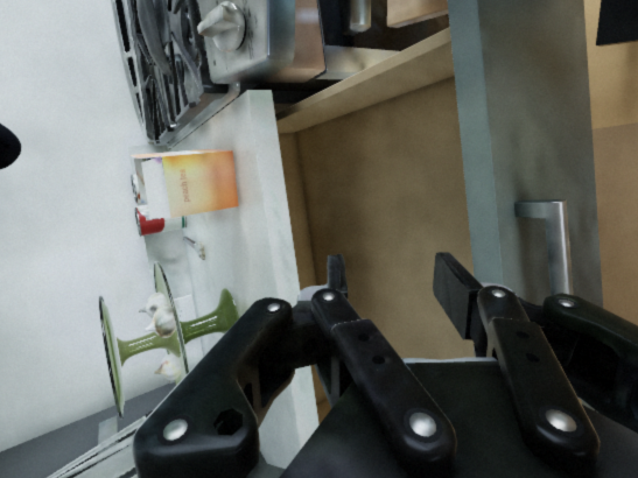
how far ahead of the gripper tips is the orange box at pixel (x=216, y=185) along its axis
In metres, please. 0.360m
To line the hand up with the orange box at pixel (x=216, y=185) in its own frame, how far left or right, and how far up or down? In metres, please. Left: 0.187m, then down: 0.029m
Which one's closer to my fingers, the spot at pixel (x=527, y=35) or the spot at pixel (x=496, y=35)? The spot at pixel (x=496, y=35)
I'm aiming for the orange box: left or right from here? Left
